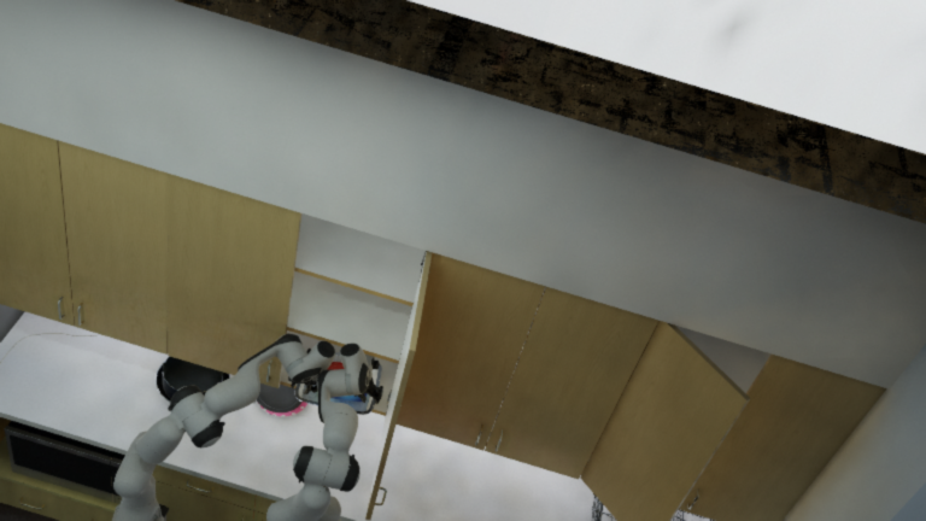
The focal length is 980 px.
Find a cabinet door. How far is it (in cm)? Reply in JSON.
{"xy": [572, 387], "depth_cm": 344.6}
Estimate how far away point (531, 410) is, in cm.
356.8
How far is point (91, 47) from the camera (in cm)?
290.5
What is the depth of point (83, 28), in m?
2.865
